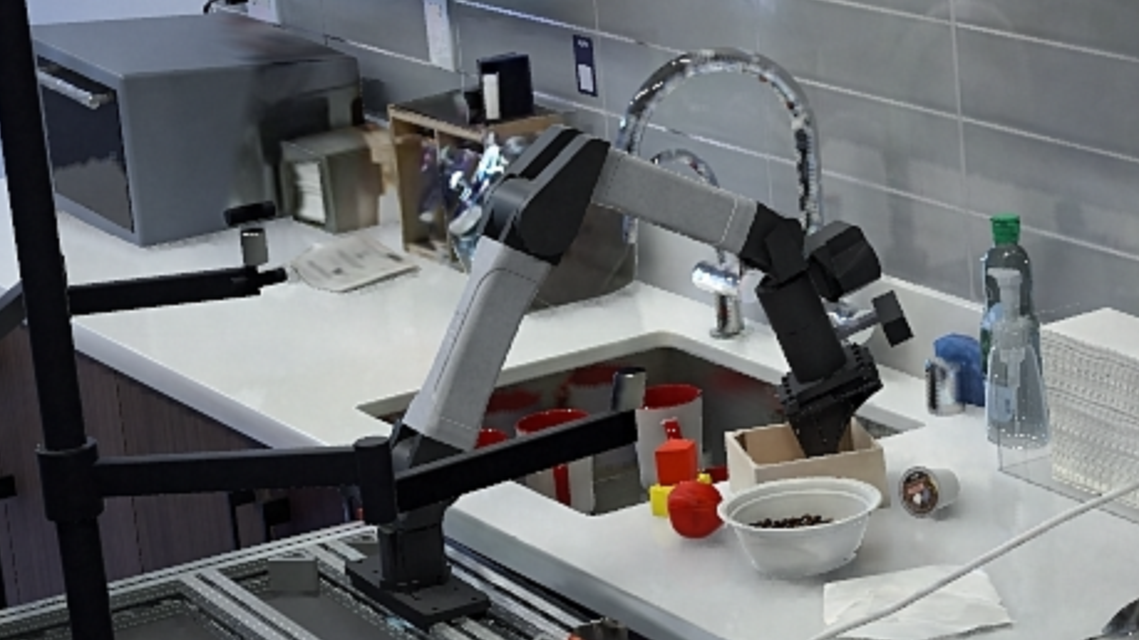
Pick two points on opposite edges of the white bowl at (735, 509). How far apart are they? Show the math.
True size ≈ 12.4 cm
Edge pixels: (734, 531), (865, 521)
Size in the image = √((865 − 734)² + (531 − 521)²) = 131 px
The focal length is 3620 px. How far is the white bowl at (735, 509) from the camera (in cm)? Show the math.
Distance = focal length × true size ÷ size in the image = 3620 × 12.4 ÷ 131 = 342.7 cm
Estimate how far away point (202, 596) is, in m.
3.507
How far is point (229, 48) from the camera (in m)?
5.056
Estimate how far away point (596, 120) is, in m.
4.562
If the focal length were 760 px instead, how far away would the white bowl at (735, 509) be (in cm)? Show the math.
Distance = focal length × true size ÷ size in the image = 760 × 12.4 ÷ 131 = 71.9 cm
